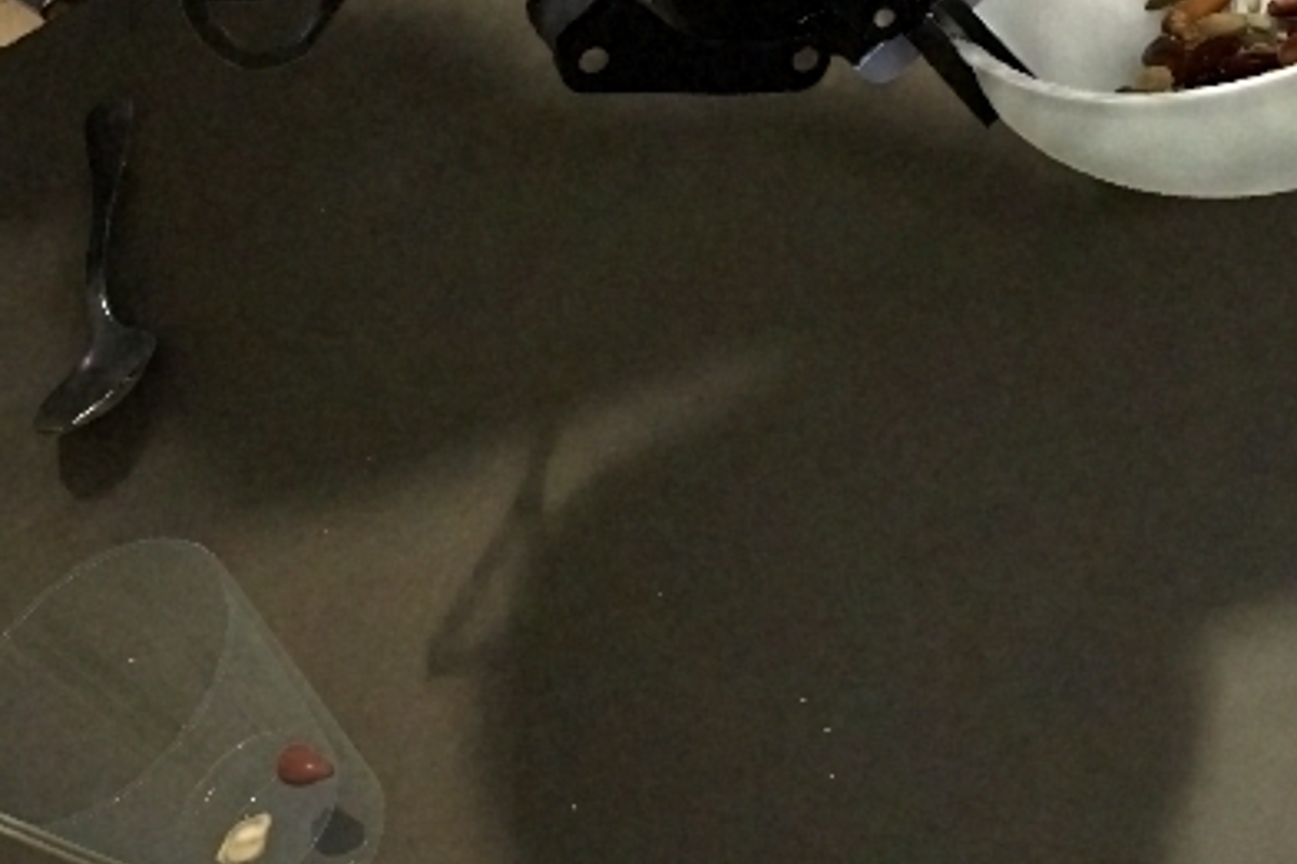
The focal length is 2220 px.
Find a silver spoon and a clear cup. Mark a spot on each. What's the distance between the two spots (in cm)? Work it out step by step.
Silver spoon: at (97, 392), depth: about 70.6 cm
Clear cup: at (226, 769), depth: about 48.8 cm
Offset across the image: about 13.1 cm
Depth offset = 70.6 - 48.8 = 21.8 cm
Total distance = sqrt(offset across the image^2 + depth offset^2) = sqrt(13.1^2 + 21.8^2) = 25.4 cm
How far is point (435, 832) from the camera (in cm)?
54.2
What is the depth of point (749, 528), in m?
0.561
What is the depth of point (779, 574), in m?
0.548
